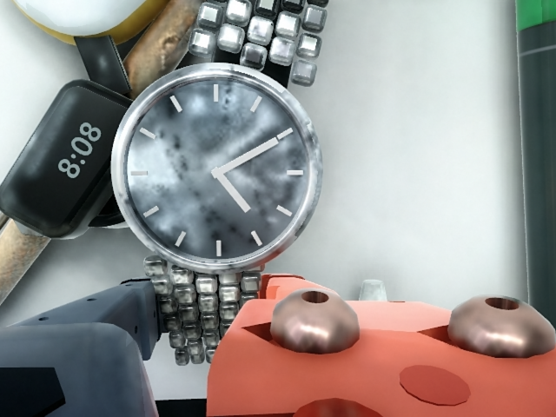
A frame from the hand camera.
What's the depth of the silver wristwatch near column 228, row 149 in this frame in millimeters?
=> 83 mm.
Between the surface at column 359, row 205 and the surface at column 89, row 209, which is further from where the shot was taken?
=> The surface at column 359, row 205.
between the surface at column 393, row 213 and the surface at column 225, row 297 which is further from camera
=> The surface at column 393, row 213.
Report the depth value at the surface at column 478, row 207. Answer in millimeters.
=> 122 mm.
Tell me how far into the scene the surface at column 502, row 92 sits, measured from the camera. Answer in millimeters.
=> 118 mm.
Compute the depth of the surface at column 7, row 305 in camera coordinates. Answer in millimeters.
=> 131 mm.
